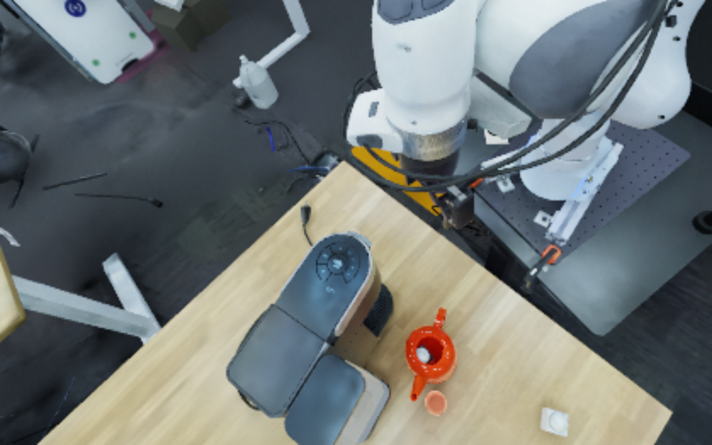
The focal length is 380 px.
depth of the water tank lid @ (316, 401)
Tell me briefly.
It's about 579 mm away.
depth of the spot at (452, 381)
Tell me briefly.
It's about 831 mm away.
depth of the red kettle @ (442, 362)
Tell me briefly.
It's about 770 mm away.
depth of the black coffee machine @ (318, 325)
Tell me briefly.
It's about 622 mm away.
